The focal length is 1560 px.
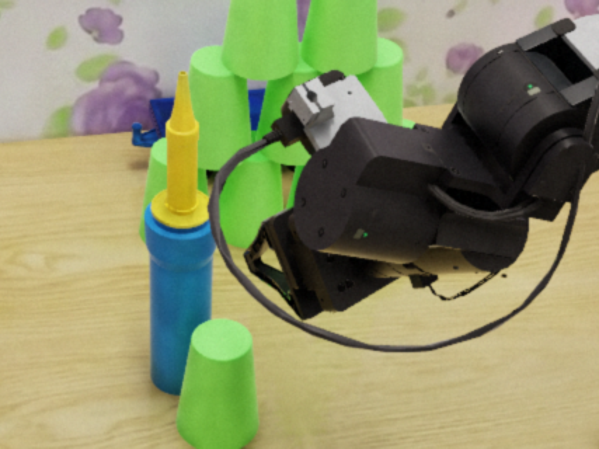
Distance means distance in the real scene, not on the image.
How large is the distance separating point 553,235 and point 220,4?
0.354 metres

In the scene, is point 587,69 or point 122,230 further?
point 122,230

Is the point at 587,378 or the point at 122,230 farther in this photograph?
the point at 122,230

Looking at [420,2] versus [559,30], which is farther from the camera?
[420,2]

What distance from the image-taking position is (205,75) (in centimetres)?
119.5

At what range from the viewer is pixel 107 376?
1.176 m

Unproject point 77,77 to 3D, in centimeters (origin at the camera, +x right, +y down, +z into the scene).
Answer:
(-19.6, -12.9, 137.5)

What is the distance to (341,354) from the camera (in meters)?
1.213

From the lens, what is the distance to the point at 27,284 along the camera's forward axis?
1.249 metres

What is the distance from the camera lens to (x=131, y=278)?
4.143 feet

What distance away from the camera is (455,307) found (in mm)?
1263

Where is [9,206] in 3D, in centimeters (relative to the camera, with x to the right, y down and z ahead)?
(-24.6, -1.5, 132.1)

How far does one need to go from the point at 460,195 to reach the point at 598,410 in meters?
0.396

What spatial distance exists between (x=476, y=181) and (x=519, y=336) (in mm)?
436

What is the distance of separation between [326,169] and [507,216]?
99 millimetres

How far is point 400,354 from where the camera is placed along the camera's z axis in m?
1.217

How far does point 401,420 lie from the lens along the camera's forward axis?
1.163 meters
